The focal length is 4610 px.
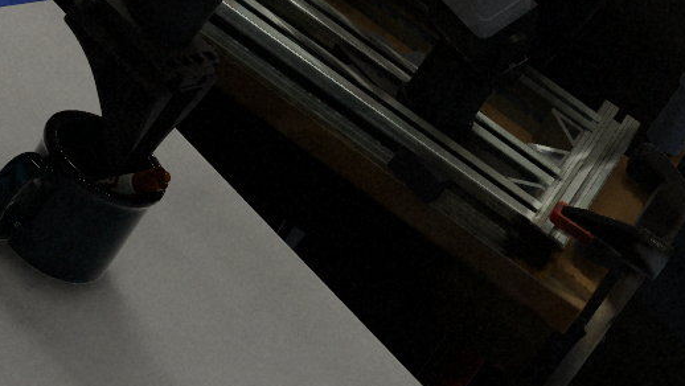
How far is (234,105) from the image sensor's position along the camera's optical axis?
3.850 metres

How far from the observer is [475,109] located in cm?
384.3

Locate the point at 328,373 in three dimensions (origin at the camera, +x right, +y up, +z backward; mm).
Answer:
(-11, -141, -3599)

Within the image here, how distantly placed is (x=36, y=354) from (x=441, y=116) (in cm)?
56.2

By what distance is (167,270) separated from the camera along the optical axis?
3589mm

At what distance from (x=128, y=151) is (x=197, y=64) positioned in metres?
0.083

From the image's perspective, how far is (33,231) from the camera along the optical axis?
11.397 ft

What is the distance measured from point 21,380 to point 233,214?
0.391 m

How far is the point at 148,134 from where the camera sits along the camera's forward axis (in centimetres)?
348.4

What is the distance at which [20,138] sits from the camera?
3.624 metres

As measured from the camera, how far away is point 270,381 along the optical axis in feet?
11.629

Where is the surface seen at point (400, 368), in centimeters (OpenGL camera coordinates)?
(4.6, -13.9, -366.2)

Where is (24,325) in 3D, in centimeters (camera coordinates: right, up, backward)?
(-23.6, -9.9, -342.2)

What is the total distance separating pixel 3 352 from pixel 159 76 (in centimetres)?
23.5

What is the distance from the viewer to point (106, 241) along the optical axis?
136.91 inches

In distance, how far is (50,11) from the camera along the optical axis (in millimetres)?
3804

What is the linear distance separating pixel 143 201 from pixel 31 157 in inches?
3.59

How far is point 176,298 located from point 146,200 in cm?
12.7
